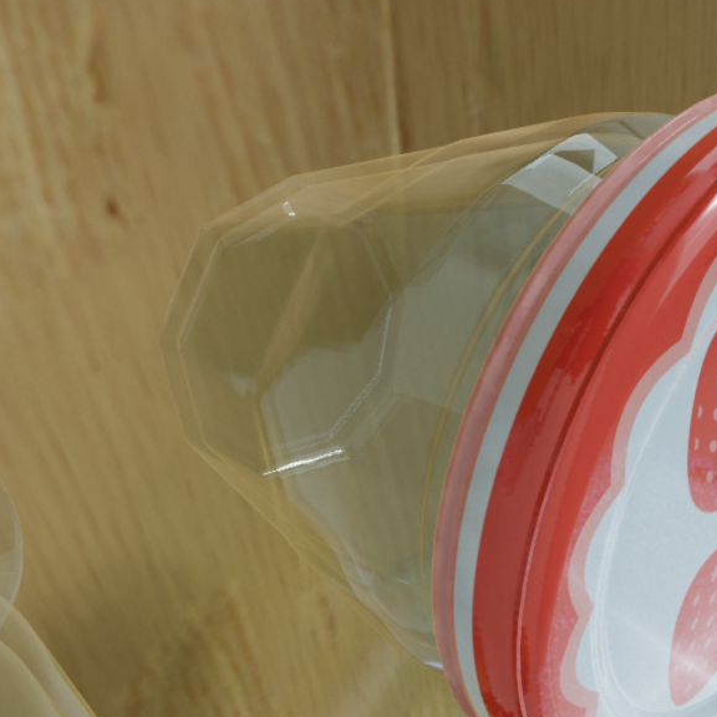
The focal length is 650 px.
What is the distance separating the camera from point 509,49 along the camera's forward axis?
177 millimetres

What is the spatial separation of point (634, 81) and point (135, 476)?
0.172m

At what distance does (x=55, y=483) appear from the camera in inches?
4.80

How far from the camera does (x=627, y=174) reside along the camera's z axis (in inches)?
2.64

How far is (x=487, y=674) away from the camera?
6.5cm

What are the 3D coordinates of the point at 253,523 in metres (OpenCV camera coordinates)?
(-0.027, 0.041, 0.158)

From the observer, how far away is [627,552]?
0.224 feet

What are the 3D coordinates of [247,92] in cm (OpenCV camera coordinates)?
(-2.3, -5.2, 13.4)

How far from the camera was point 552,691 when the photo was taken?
0.065 meters

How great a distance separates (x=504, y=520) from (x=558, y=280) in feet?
0.069

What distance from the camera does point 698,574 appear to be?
0.079 meters

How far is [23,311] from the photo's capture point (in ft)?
0.367

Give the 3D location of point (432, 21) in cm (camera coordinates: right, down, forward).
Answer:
(1.3, -7.3, 16.0)

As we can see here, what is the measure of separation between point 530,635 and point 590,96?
171mm

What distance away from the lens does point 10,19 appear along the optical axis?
0.103 m
